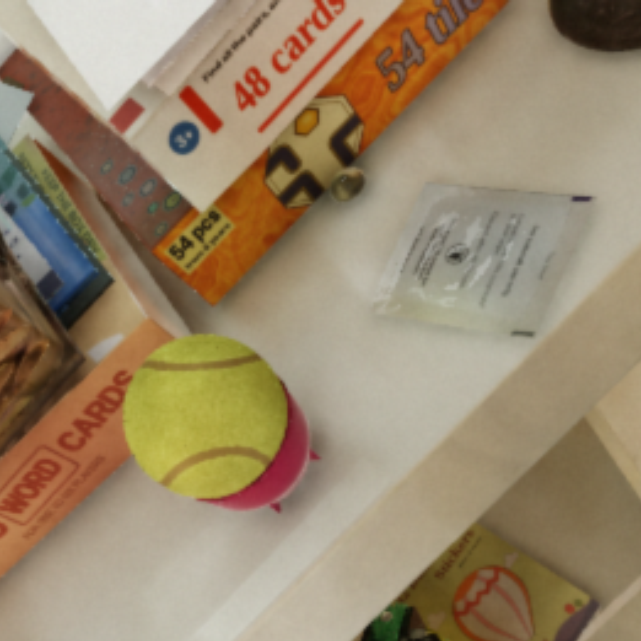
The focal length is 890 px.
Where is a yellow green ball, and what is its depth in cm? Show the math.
Position in the image: (209, 421)
Opposite edges: (155, 481), (252, 350)
Apparent span = sqrt((252 - 155)^2 + (481 - 350)^2) = 163 px
Physical span ≈ 6.1 cm
Depth = focal length * physical span / apparent span = 890 * 6.1 / 163 = 33.3 cm
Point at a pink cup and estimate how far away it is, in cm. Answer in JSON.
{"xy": [295, 467], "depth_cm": 34.6}
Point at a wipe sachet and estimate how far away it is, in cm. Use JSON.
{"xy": [435, 264], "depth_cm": 37.3}
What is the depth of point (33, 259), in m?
0.446
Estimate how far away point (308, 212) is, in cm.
43.9
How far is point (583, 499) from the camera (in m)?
0.692
